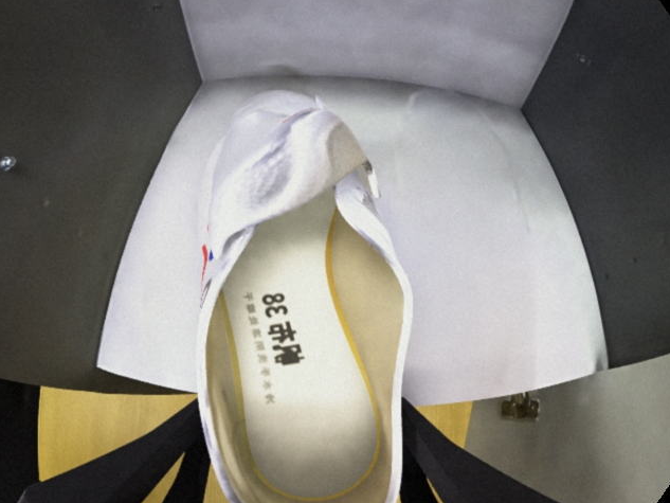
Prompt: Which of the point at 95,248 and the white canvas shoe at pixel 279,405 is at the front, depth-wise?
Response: The white canvas shoe at pixel 279,405.

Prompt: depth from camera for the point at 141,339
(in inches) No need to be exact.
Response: About 6 inches.

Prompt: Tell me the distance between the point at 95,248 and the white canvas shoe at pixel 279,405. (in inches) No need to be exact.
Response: About 6 inches.

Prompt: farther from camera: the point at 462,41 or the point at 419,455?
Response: The point at 462,41.

